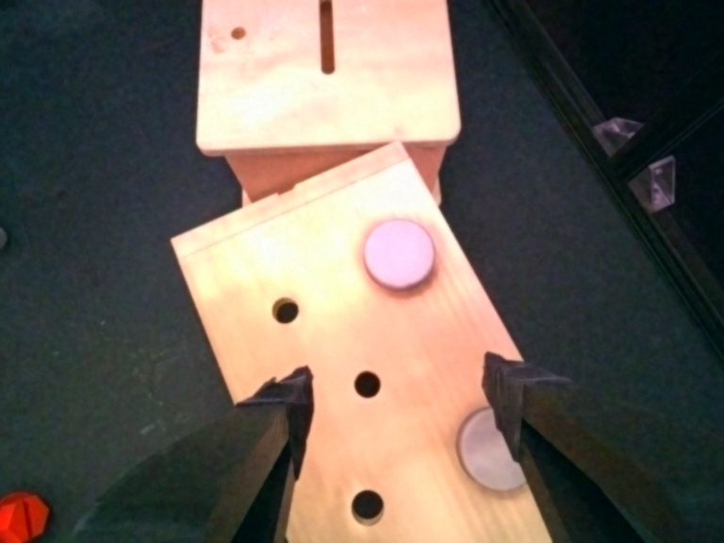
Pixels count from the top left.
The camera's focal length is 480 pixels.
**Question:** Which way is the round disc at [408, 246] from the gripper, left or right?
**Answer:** Right

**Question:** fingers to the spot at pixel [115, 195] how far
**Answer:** Approx. 324mm

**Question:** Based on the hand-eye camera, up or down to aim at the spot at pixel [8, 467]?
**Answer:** Down

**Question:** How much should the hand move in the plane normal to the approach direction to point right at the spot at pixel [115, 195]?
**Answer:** 199mm left and 22mm down

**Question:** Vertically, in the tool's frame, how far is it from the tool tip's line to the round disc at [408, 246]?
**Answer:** 3mm up

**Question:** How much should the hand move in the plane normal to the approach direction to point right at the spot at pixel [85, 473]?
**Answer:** 196mm left and 177mm down

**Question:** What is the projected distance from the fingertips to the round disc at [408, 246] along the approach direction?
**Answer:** Approx. 86mm

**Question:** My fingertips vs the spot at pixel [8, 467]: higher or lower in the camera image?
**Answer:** Higher

